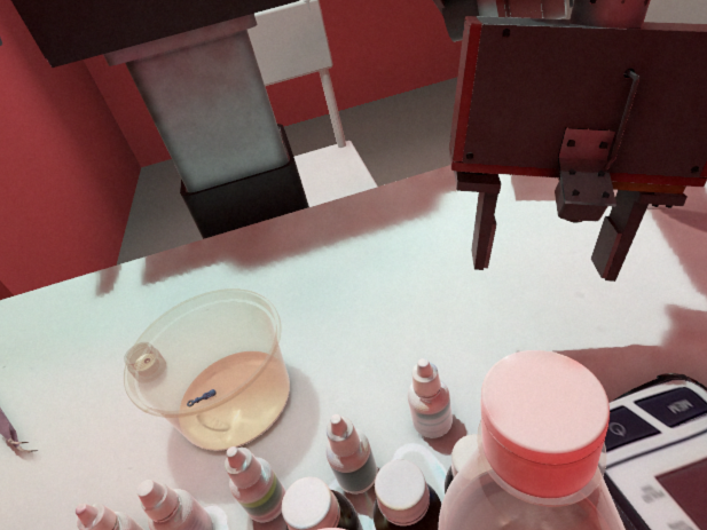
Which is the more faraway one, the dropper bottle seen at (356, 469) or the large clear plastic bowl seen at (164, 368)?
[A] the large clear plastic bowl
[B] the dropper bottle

A

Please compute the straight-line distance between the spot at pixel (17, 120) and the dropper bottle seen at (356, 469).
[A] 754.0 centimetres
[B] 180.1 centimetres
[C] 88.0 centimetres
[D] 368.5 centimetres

B

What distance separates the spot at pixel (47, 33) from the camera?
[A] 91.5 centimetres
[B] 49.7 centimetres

B

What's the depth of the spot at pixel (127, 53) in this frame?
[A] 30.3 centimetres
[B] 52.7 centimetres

B

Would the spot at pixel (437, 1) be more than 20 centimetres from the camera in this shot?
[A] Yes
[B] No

A

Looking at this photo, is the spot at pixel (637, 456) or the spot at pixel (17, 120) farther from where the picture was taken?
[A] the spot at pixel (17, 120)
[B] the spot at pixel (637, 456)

A

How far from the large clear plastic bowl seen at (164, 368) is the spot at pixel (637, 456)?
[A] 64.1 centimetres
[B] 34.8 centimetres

B

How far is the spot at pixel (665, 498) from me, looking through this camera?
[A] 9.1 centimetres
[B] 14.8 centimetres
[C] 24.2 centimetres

C

